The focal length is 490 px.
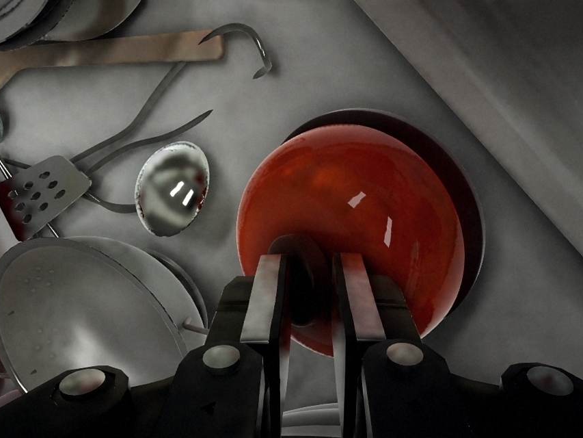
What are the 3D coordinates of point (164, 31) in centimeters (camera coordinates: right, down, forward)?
(-4.5, -6.7, 17.6)

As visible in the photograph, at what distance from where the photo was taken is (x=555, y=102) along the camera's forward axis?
12.9cm

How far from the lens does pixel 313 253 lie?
0.112 m

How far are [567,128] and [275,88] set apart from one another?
91mm

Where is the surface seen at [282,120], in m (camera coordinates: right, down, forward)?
(-0.003, -0.035, 0.170)

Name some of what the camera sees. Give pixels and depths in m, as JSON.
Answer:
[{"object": "metal utensil", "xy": [58, 170], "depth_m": 0.204}, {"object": "small steel ladle", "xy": [184, 168], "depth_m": 0.172}]

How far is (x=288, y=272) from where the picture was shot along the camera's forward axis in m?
0.109

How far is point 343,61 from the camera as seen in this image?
156 millimetres

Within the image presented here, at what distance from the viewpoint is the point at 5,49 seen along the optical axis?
0.512ft

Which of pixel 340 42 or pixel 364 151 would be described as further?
pixel 340 42

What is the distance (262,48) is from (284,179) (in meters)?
0.058

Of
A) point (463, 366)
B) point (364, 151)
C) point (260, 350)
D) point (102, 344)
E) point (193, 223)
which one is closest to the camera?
point (260, 350)

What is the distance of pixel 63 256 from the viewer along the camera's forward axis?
205mm

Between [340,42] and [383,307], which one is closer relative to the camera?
[383,307]

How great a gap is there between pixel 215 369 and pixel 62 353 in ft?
0.608

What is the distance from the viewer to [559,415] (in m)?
0.059

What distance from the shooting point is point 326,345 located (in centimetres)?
12.8

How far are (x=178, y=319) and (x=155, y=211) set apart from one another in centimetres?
3.9
